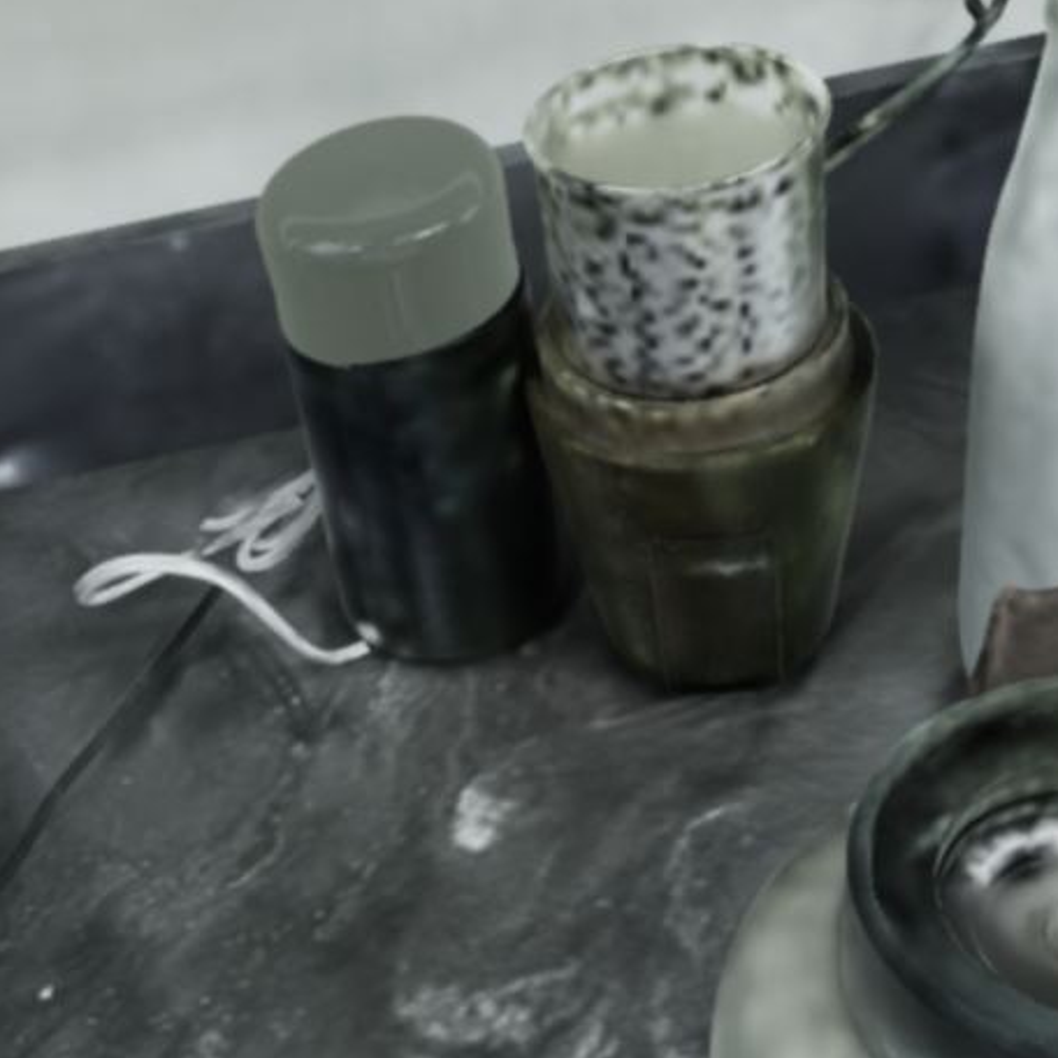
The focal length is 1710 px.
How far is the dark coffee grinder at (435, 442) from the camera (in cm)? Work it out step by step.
True size ~ 18.8 cm
Edge pixels: (362, 123), (483, 651)
Size in the image = sqrt((483 - 362)**2 + (651 - 123)**2) = 542 px
Depth = focal length * true size / size in the image = 1710 * 18.8 / 542 = 59.3 cm
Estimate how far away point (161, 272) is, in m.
0.69
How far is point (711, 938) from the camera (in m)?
0.52
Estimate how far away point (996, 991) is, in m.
0.31
